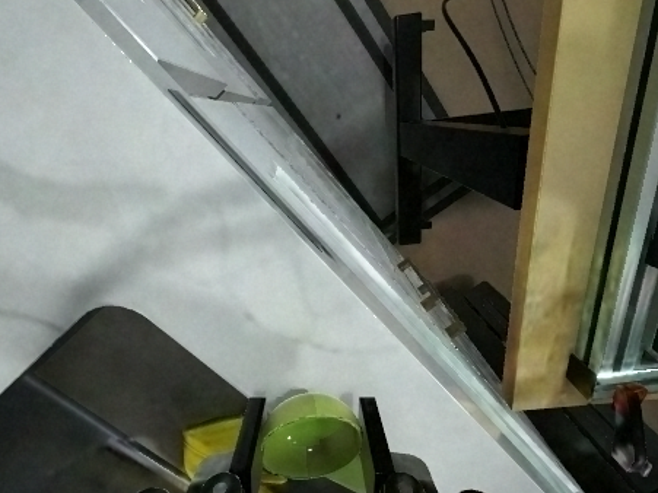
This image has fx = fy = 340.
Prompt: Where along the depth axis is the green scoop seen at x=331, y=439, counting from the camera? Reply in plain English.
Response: The camera depth at the green scoop seen at x=331, y=439 is 152 mm.

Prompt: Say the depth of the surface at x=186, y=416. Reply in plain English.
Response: The range from the camera to the surface at x=186, y=416 is 498 mm.

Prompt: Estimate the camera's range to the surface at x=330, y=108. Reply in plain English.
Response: In this image, the depth of the surface at x=330, y=108 is roughly 996 mm.

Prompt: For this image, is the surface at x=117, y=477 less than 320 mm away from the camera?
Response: No

